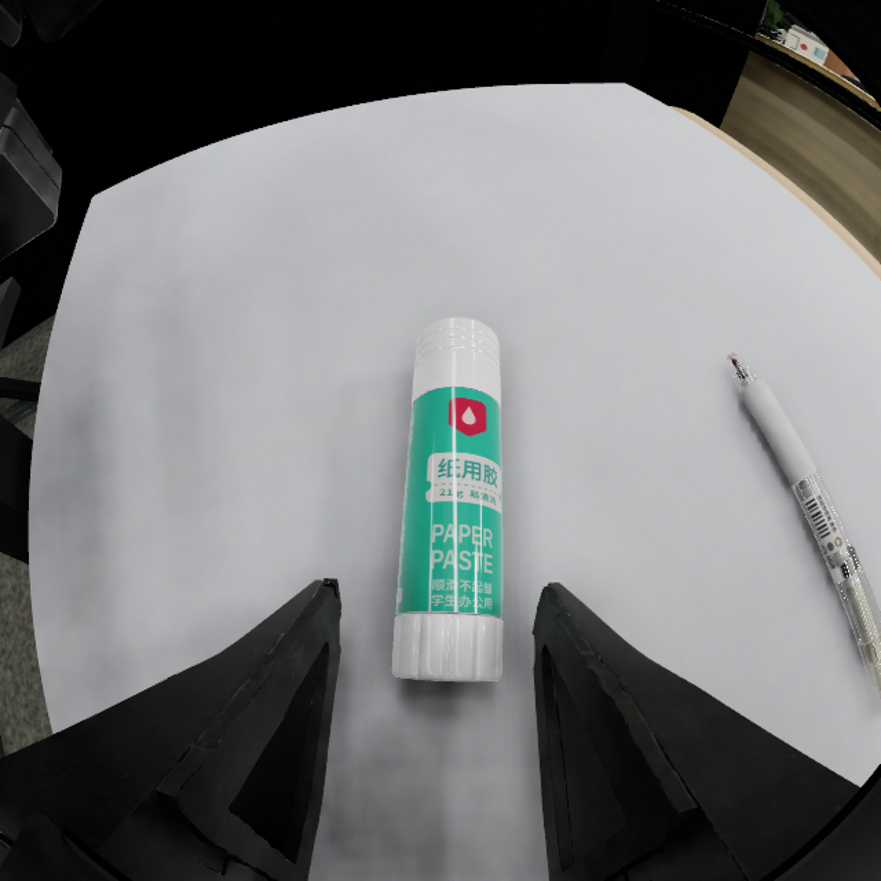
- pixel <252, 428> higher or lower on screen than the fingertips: higher
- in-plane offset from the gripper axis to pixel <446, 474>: 0.2 centimetres right, then 2.2 centimetres up
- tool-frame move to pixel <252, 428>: 6.2 centimetres left, then 1.7 centimetres up, then 5.6 centimetres forward
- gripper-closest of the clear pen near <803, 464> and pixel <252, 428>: pixel <252, 428>
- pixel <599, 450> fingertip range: 7.2 centimetres
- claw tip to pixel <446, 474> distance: 3.0 centimetres
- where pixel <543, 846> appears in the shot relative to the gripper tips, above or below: below
